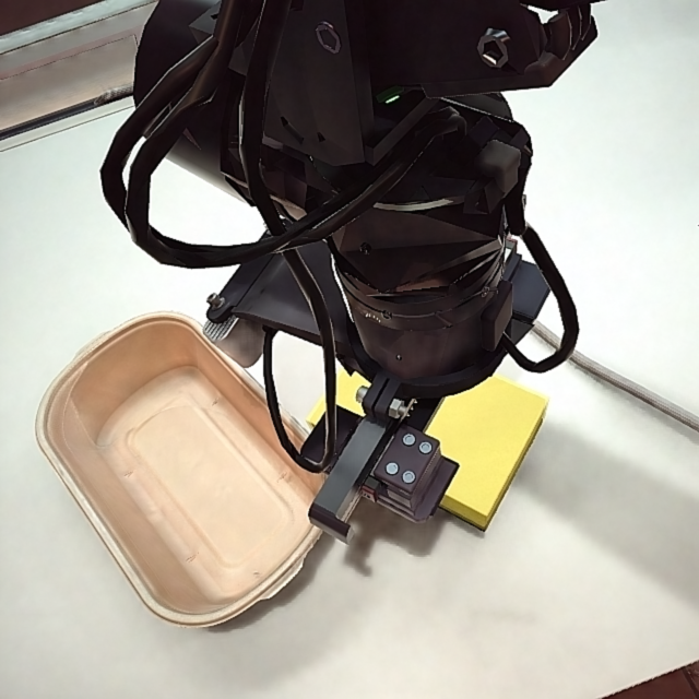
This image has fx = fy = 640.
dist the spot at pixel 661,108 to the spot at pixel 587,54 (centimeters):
8
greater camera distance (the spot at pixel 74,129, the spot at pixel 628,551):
spot at pixel 74,129
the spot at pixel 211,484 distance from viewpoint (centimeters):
38
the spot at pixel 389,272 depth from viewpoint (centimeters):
18
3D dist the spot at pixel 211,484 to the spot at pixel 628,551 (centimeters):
23
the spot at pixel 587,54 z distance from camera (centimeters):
53
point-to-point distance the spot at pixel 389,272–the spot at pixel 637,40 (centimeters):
47
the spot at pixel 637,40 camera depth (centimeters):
52
